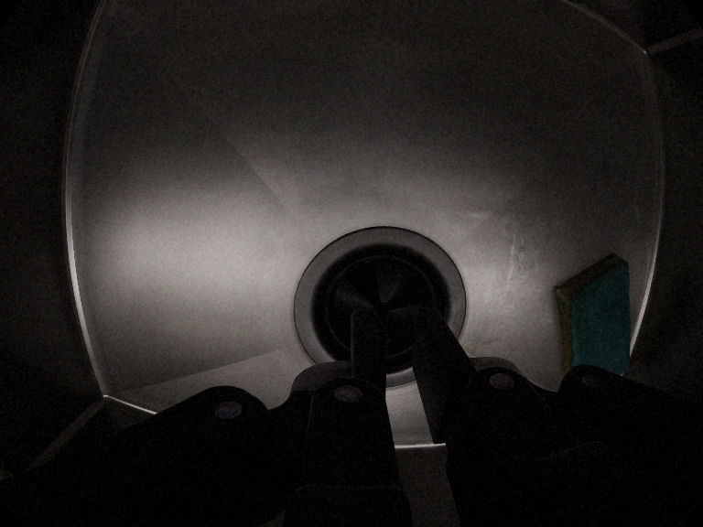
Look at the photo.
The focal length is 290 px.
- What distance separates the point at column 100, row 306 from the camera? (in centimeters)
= 17.4
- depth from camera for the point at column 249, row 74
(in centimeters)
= 14.6
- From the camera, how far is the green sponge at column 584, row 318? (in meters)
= 0.160
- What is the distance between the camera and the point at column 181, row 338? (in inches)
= 7.2
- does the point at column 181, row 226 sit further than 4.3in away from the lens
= Yes.
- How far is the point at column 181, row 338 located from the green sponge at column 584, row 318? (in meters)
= 0.293
